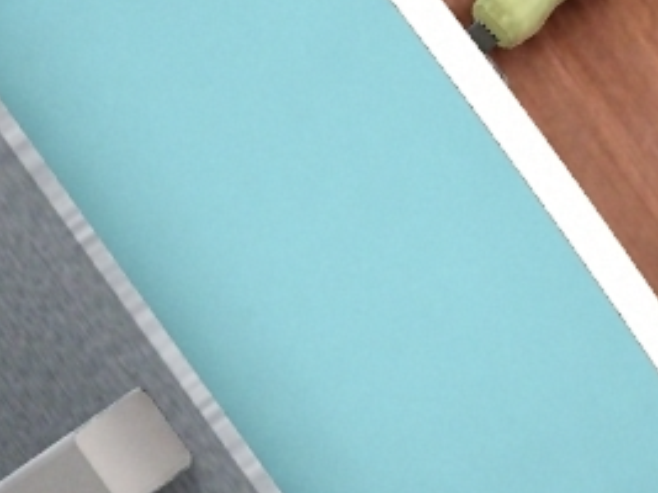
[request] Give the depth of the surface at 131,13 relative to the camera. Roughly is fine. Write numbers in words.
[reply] Thirty-four inches
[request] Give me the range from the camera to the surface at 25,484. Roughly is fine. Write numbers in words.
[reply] Thirty-four inches
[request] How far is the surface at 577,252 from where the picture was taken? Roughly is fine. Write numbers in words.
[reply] Thirty-five inches
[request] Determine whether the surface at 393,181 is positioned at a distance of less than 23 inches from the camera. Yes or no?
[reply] No
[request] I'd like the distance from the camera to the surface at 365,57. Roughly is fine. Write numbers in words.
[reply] Thirty-four inches
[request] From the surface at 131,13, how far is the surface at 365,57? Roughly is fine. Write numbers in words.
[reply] Two inches
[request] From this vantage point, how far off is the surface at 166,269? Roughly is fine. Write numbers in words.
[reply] Thirty-four inches
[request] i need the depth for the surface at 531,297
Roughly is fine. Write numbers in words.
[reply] Thirty-four inches
